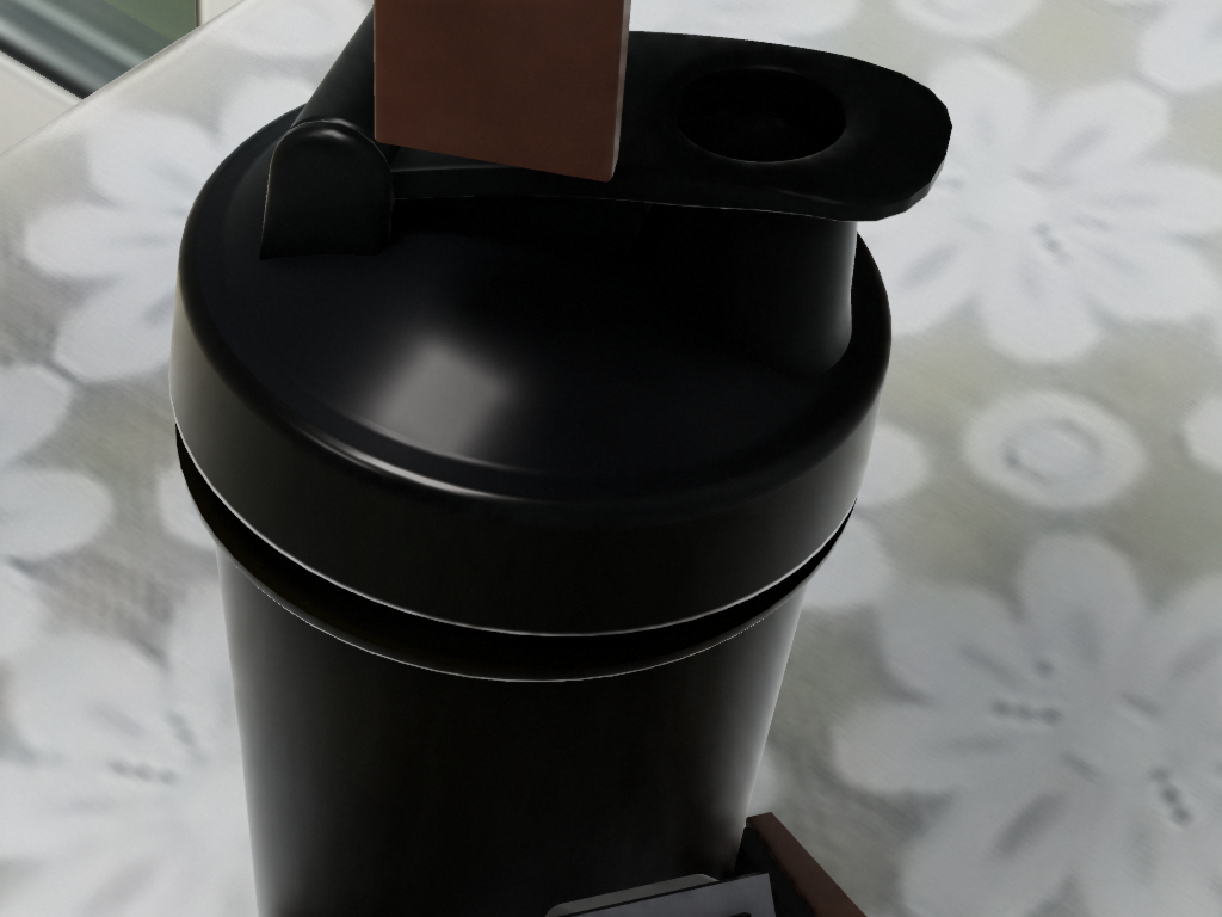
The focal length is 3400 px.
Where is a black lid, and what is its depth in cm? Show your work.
Position in the image: (452, 448)
Edge pixels: (176, 280), (887, 369)
Size in the image = sqrt((887 - 176)^2 + (369 - 280)^2) = 717 px
Real size: about 8.8 cm
Depth = focal length * real size / size in the image = 3400 * 8.8 / 717 = 41.7 cm
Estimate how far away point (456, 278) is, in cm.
40.4
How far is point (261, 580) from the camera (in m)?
0.418
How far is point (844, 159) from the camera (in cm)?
39.4
